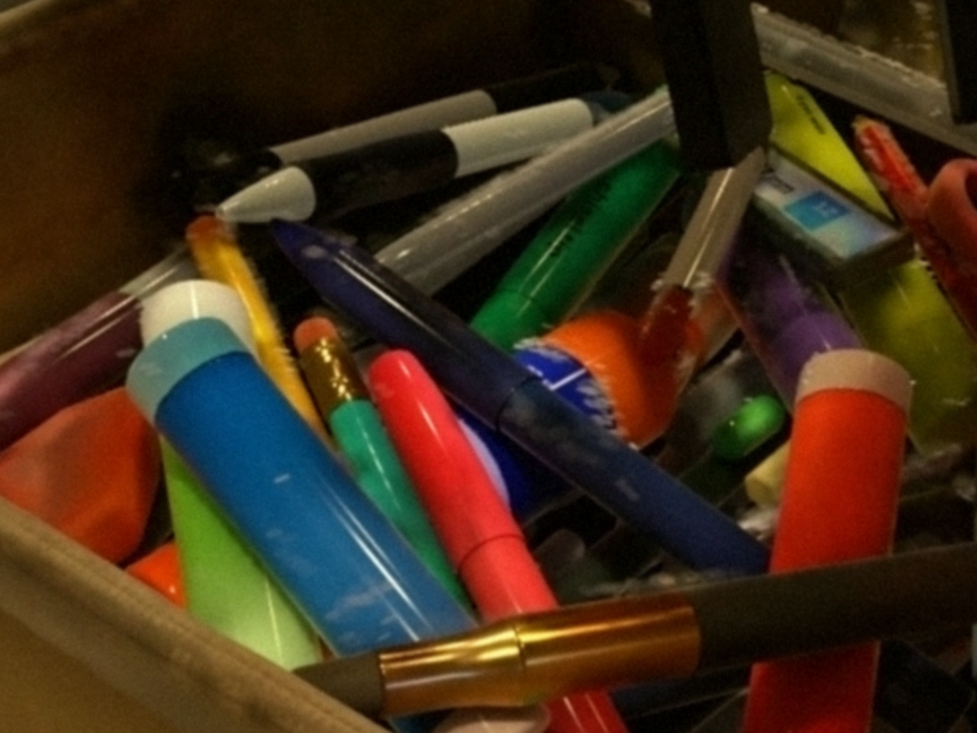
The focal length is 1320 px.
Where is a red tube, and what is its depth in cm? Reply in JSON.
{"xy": [834, 524], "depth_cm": 17.5}
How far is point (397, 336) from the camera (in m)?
0.21
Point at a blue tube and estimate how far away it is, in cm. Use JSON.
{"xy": [191, 396], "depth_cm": 16.2}
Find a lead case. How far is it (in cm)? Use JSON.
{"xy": [824, 230], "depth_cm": 25.0}
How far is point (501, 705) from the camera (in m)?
0.15
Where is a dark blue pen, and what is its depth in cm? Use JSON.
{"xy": [716, 543], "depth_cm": 19.1}
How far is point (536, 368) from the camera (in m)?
0.22
